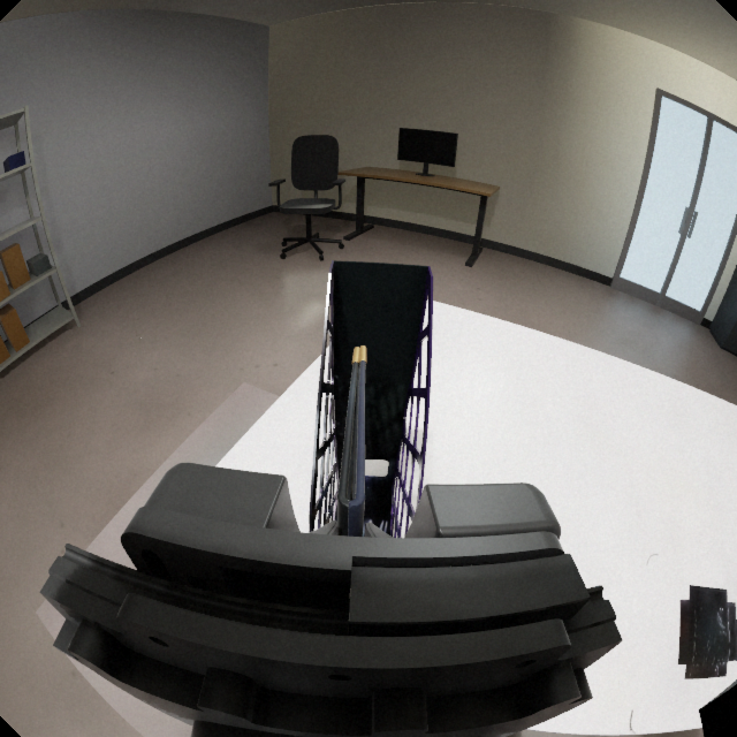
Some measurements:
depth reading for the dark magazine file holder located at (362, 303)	11 inches
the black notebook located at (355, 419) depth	7 inches
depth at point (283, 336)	80 inches
